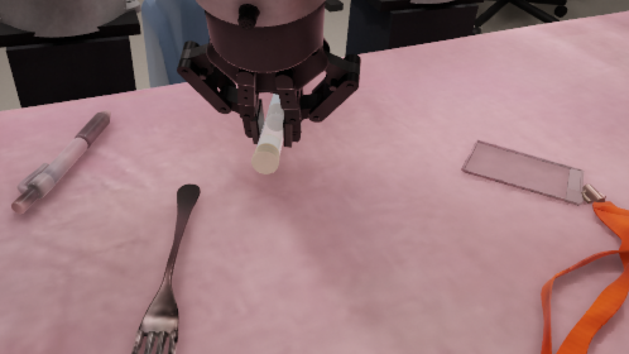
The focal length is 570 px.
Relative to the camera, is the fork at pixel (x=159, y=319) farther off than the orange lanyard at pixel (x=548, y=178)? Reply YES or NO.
NO
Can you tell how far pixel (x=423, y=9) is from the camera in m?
0.823 meters or so.
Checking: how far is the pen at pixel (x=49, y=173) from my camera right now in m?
I'd say 0.439 meters.
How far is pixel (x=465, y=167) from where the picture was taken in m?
The camera is 0.502 meters from pixel (x=465, y=167).
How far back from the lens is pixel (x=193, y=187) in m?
The depth is 0.456 meters.
